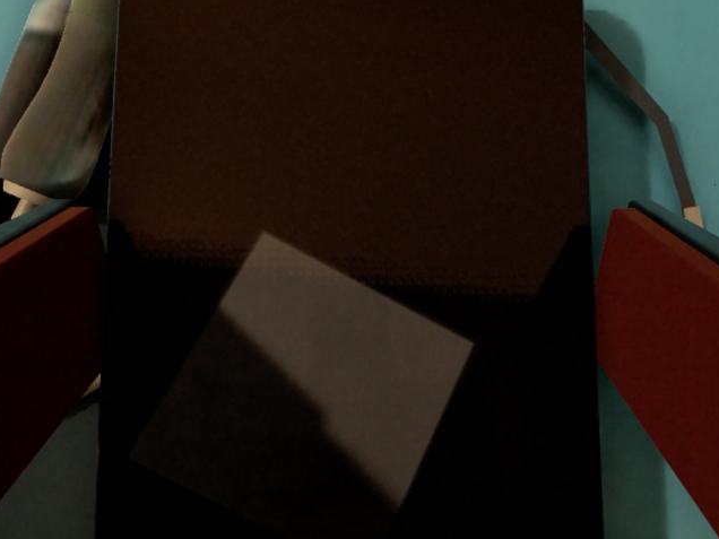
Point (274, 323) from point (68, 240), distance? (Unit: inches)
1.2
Work out how far point (23, 122) is from point (292, 106). (Unit: inches)
2.0
What distance is point (643, 448) from the camera at? (Unit: inches)
3.9
